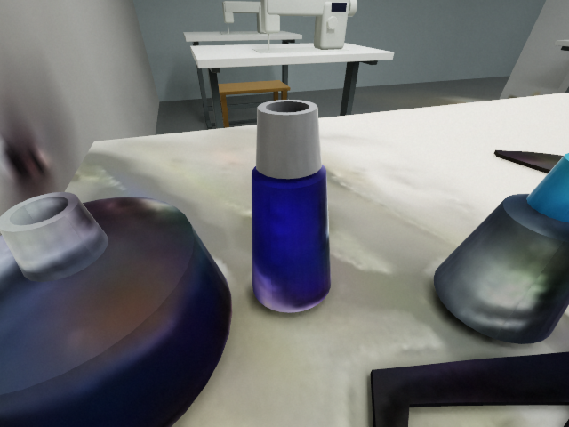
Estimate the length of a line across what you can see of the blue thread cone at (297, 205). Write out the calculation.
True span ≈ 4.1 cm
Edges: (251, 206), (327, 205)
Span in the image = √((327 - 251)² + (206 - 205)²) = 76 px
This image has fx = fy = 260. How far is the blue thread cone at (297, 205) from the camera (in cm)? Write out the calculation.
Depth = focal length · true span / span in the image = 260 · 4.1 / 76 = 14.0 cm
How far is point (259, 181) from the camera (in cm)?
12.6
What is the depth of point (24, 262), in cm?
10.7
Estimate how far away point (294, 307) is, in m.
0.170
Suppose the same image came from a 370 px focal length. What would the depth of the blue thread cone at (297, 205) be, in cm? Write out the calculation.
Depth = focal length · true span / span in the image = 370 · 4.1 / 76 = 20.0 cm
